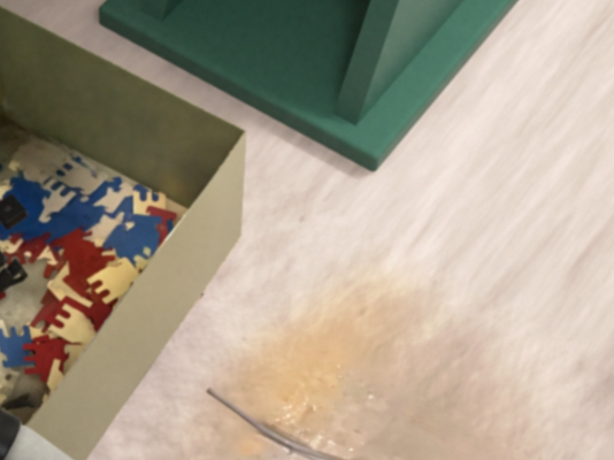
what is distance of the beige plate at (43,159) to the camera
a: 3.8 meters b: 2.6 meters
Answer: a
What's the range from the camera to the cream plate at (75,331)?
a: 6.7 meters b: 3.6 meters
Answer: b
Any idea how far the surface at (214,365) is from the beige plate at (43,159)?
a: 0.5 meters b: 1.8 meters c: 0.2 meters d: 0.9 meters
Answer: a
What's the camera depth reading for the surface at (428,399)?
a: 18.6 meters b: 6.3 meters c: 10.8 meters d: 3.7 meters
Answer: d
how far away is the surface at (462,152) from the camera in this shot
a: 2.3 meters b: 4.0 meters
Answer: b
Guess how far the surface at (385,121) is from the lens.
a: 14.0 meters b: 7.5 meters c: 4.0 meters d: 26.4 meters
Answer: c
